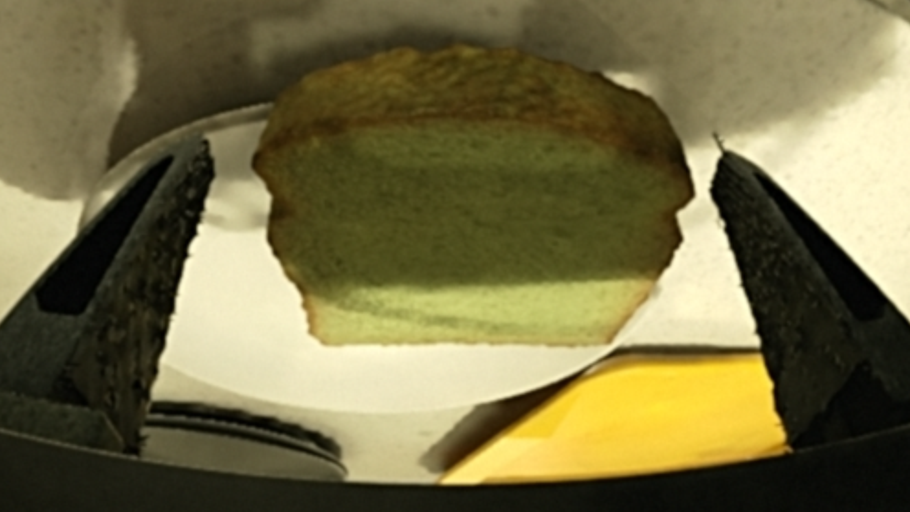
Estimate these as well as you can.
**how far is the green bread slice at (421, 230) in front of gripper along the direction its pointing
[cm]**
0.7 centimetres

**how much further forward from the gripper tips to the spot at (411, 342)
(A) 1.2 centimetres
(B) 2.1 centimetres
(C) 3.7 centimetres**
(C)

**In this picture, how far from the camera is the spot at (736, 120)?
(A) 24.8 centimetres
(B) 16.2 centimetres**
(B)

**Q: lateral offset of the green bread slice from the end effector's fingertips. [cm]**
left: 1.0 centimetres

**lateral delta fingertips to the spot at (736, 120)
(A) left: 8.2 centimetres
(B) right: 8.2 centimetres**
(B)

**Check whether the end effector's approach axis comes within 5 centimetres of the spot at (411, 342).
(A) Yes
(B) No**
(B)

